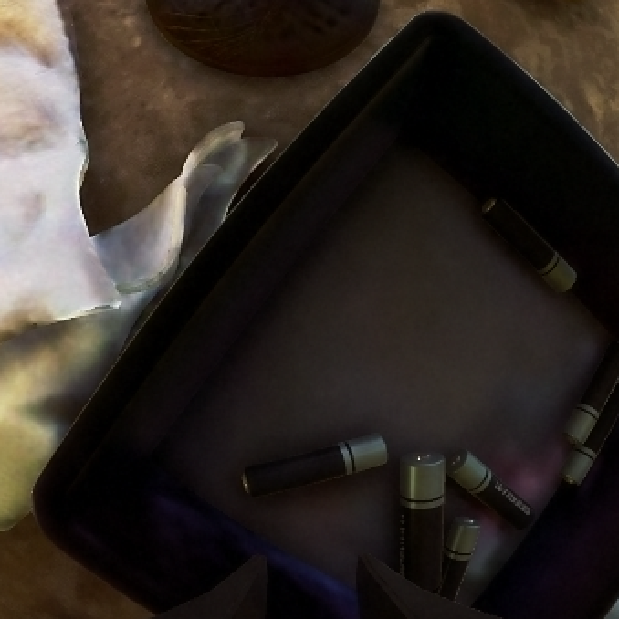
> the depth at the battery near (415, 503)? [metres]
I'd say 0.134 m.
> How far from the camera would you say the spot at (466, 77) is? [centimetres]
Looks like 11.6 cm.
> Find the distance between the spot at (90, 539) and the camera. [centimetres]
Its depth is about 9.0 cm.
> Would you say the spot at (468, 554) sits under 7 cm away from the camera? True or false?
false
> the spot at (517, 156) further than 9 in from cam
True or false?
false
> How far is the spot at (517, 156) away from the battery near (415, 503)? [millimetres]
Roughly 112 mm.
